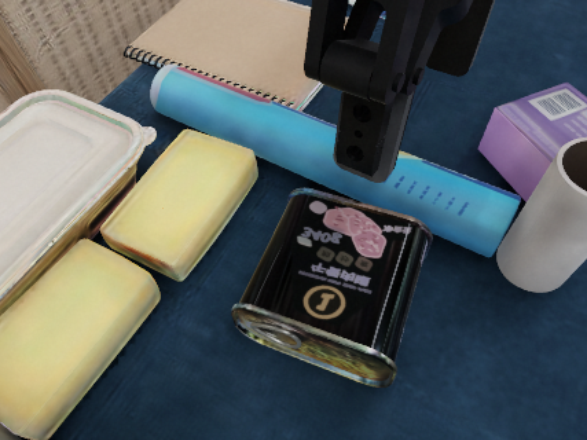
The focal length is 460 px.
**Question:** What's the camera depth reading for the yellow sponge at (164, 231)?
**Answer:** ~30.3 cm

**Question:** Which object lies further away from the lens, the black tin can at (360, 300) or the spot at (72, 127)?
**Answer:** The spot at (72, 127)

**Question:** does the spot at (539, 371) sit further than 60 cm away from the lens
**Answer:** No

**Question:** How far is the spot at (157, 51) from where the picture was taken?
**Answer:** ~46.8 cm

**Question:** What is the depth value of the spot at (457, 189)?
**Answer:** ~30.3 cm

**Question:** How far does the spot at (330, 105) lie from the point of view of this shot?
**Answer:** ~42.2 cm

**Question:** Need depth of the spot at (102, 13) from the camera.
**Answer:** ~79.3 cm

**Question:** Q: distance between the yellow sponge at (164, 231) and the spot at (72, 127)?
**Answer:** ~11.3 cm

